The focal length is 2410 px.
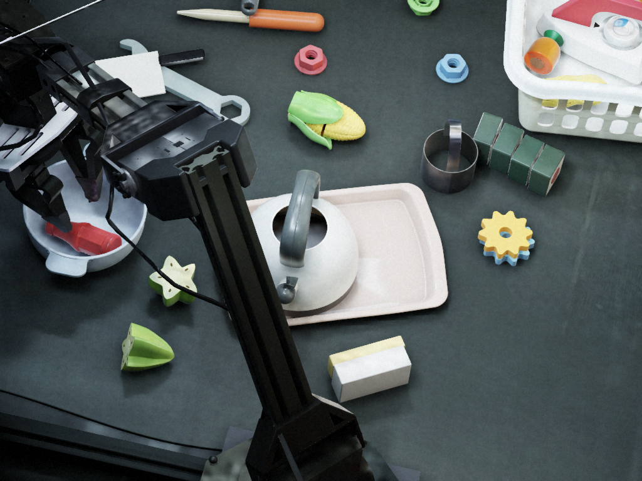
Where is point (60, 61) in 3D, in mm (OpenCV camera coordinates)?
(-228, -157, 2111)

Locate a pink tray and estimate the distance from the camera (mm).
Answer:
[386,237], 2412 mm

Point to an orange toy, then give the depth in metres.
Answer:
[536, 60], 2.516 metres

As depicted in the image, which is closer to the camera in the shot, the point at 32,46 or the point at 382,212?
the point at 32,46

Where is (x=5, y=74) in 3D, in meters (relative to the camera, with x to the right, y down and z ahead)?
(-0.277, -0.146, 2.120)

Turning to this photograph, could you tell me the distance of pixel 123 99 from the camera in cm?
206.9

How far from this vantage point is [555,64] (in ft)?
8.28

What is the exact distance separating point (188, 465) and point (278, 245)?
0.23m

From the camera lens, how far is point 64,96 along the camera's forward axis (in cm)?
210.4

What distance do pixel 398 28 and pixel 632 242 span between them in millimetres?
350

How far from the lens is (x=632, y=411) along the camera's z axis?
232.2 centimetres

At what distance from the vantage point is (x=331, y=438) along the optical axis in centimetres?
210.0

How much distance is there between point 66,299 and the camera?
235.2 cm

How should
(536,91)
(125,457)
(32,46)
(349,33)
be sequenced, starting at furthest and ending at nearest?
(349,33)
(536,91)
(125,457)
(32,46)

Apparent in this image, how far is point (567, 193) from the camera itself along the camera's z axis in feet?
8.07

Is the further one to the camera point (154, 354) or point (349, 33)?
point (349, 33)

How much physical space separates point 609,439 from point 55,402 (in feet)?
1.74

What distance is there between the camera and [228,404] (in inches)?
90.50

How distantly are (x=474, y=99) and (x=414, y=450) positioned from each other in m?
0.42
